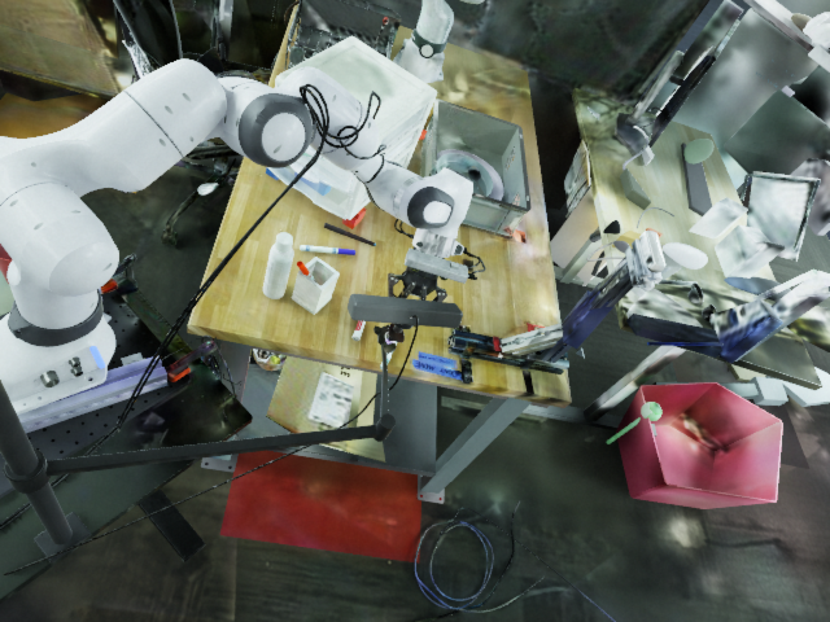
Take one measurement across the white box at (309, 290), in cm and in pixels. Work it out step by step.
Physical size ≈ 11.5 cm
Edge pixels: (299, 305), (329, 265)
Size in pixels = √((329 - 299)² + (305 - 265)²) = 50 px
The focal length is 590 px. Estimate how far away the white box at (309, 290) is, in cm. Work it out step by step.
Distance = focal length · physical size / size in pixels = 590 · 11.5 / 50 = 135.7 cm
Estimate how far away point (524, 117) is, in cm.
213.5
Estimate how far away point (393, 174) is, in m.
1.196
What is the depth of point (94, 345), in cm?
95.8
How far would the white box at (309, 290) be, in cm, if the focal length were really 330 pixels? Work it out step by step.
Distance = focal length · physical size / size in pixels = 330 · 11.5 / 50 = 75.9 cm
